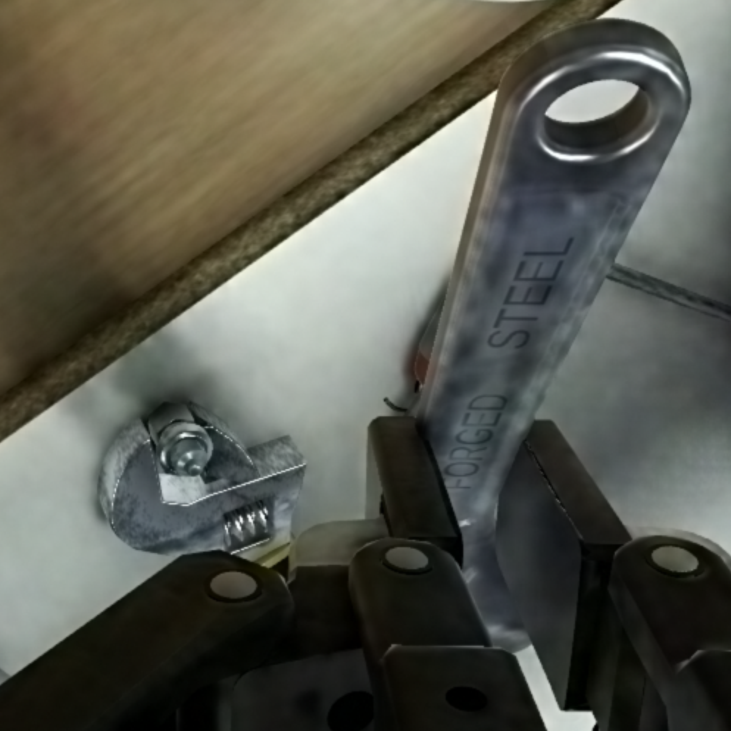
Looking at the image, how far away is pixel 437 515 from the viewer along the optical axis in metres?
0.145

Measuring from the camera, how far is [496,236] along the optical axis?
0.429 ft

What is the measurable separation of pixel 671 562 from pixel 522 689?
0.111ft

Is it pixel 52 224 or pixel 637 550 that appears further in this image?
pixel 52 224

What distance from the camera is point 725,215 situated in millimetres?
379

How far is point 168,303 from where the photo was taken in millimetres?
311

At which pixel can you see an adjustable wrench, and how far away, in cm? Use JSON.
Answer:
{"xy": [202, 503], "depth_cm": 33.0}

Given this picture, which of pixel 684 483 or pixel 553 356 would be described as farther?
pixel 684 483

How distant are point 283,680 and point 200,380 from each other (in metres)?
0.206

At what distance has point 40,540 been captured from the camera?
33.0 cm

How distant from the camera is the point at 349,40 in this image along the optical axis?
30.1cm

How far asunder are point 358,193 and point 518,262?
17.9 centimetres

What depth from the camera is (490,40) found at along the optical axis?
0.321 m

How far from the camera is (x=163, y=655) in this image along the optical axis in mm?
112

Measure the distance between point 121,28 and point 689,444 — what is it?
0.848 ft

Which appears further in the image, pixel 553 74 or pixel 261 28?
pixel 261 28

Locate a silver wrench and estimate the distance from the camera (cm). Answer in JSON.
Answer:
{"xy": [521, 327], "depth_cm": 14.5}

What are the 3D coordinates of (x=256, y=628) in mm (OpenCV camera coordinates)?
(-10, 25, 119)

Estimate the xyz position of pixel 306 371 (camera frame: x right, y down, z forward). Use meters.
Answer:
(-0.016, 0.001, 0.338)
